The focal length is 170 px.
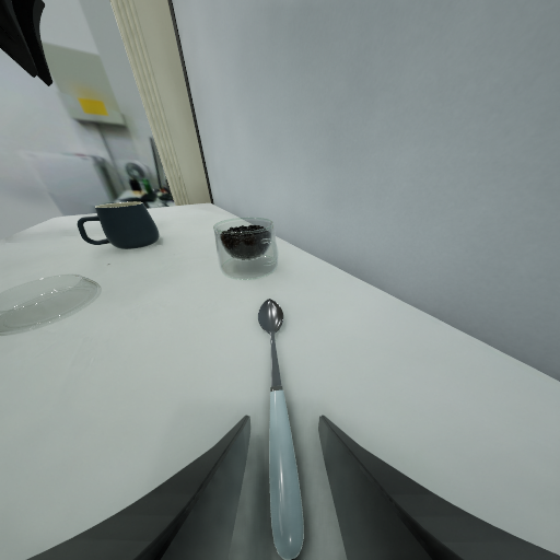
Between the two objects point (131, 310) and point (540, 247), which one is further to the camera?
point (131, 310)

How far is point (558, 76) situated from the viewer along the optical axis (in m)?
0.109

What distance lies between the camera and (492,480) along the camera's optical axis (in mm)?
87

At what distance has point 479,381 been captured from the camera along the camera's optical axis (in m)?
0.128

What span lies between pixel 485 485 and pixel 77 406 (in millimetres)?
250

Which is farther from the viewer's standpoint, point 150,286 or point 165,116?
point 165,116

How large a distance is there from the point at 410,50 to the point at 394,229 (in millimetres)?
165

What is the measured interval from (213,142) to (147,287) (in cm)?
73.6

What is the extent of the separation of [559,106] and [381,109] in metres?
0.133

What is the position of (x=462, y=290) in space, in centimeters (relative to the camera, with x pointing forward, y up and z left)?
(17.9, -1.1, -19.4)

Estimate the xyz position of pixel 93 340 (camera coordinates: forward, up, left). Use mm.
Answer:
(165, -60, 183)

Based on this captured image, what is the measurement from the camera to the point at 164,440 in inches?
4.02

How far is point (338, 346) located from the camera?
15.6cm

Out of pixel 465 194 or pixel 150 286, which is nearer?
pixel 465 194

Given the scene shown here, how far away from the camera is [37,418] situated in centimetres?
11.2

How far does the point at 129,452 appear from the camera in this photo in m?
0.098

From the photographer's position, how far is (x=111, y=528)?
30 millimetres
